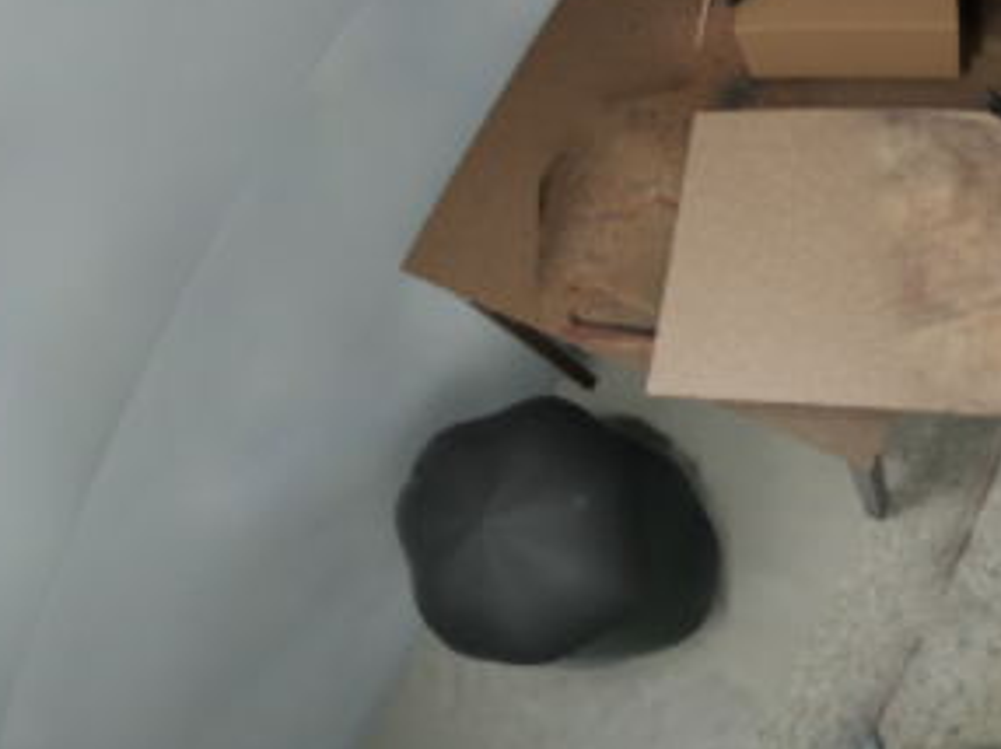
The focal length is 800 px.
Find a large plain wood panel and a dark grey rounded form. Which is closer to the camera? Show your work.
Large plain wood panel: at (901, 250), depth ~ 93.0 cm
Dark grey rounded form: at (593, 526), depth ~ 115.6 cm
Comparison: 93.0 < 115.6
Answer: large plain wood panel
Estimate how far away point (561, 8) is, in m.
1.34
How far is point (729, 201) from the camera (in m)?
1.05
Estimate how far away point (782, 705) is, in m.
1.43
